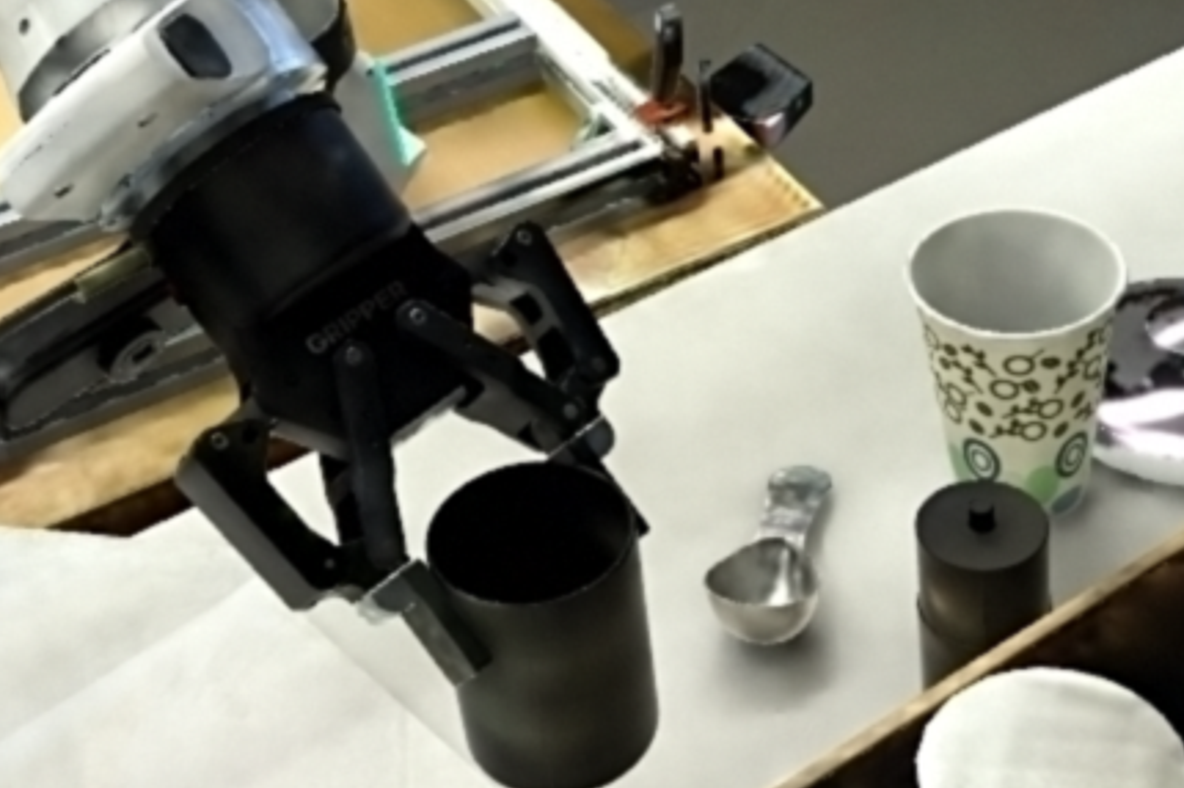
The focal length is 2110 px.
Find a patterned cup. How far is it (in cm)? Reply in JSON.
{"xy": [1025, 384], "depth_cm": 84.0}
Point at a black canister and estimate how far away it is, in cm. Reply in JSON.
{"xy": [508, 566], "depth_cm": 68.0}
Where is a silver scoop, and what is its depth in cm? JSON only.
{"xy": [769, 571], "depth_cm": 88.1}
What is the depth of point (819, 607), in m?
0.870
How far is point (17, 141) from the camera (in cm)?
59.4
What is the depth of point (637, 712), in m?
0.650
